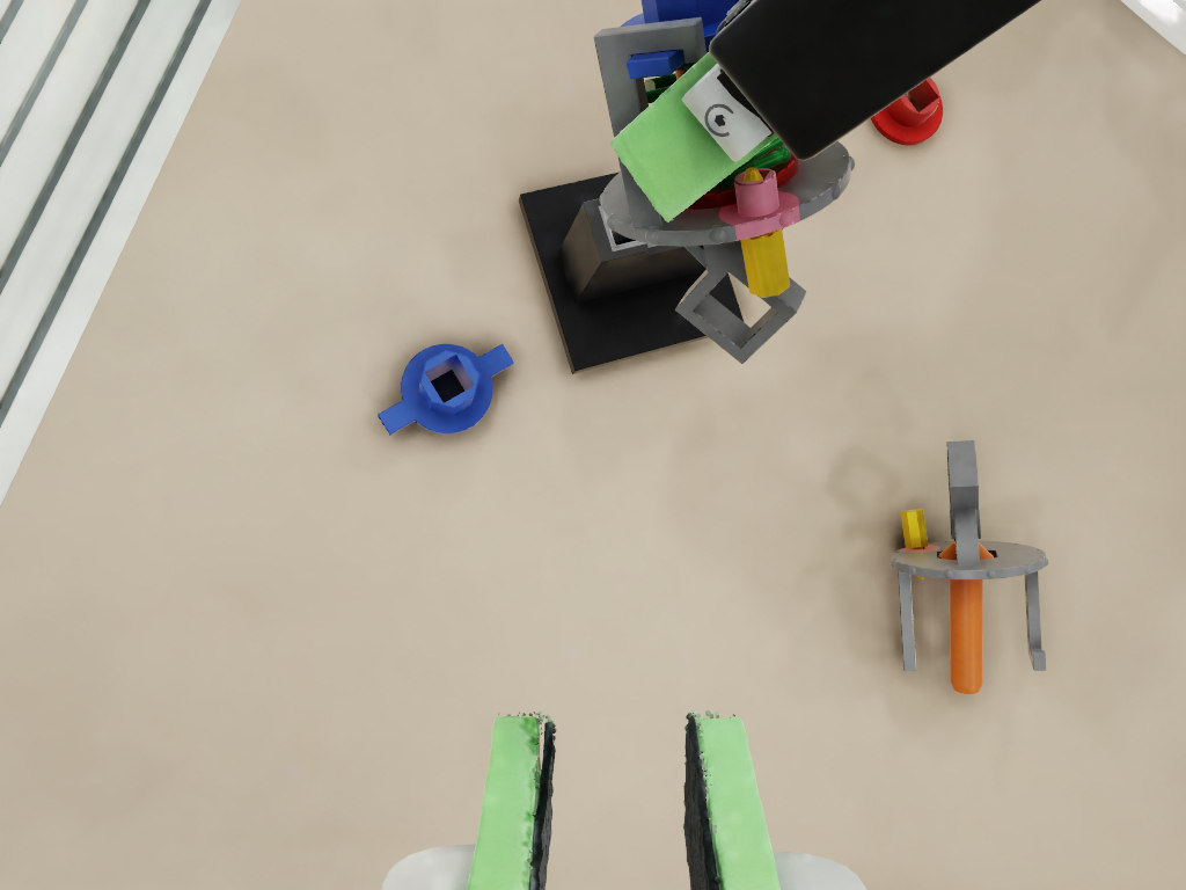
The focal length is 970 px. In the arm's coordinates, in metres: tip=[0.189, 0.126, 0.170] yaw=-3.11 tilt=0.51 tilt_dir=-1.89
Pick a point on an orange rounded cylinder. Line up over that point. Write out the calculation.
Orange rounded cylinder: at (963, 680)
Spot straight below the gripper: (476, 654)
Gap right in the image ≈ 0.215 m
Gap up in the image ≈ -0.011 m
Image right, in the arm's axes = (cos(yaw), sin(yaw)) = (cos(-3.11), sin(-3.11)) = (-1.000, -0.032)
Image up, in the arm's axes = (-sin(yaw), cos(yaw)) = (0.032, -1.000)
Move = gap right × image right + gap up × image up = 0.215 × (-1.000, -0.032) + (-0.011) × (0.032, -1.000) = (-0.215, 0.004) m
Target = tip + move = (0.189, 0.126) + (-0.215, 0.004) = (-0.026, 0.130) m
Length of the move = √((-0.215)² + 0.004²) = 0.215 m
Lined up to begin with (within 0.02 m)? 0.215 ≥ 0.02, so no
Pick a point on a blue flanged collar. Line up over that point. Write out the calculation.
Blue flanged collar: at (427, 367)
Spot straight below the gripper: (476, 654)
Gap right in the image ≈ -0.025 m
Gap up in the image ≈ 0.117 m
Image right, in the arm's axes = (cos(yaw), sin(yaw)) = (cos(-3.11), sin(-3.11)) = (-1.000, -0.032)
Image up, in the arm's axes = (-sin(yaw), cos(yaw)) = (0.032, -1.000)
Move = gap right × image right + gap up × image up = -0.025 × (-1.000, -0.032) + 0.117 × (0.032, -1.000) = (0.029, -0.116) m
Target = tip + move = (0.189, 0.126) + (0.029, -0.116) = (0.218, 0.010) m
Length of the move = √(0.029² + (-0.116)²) = 0.120 m
Lined up to begin with (within 0.02 m)? 0.120 ≥ 0.02, so no
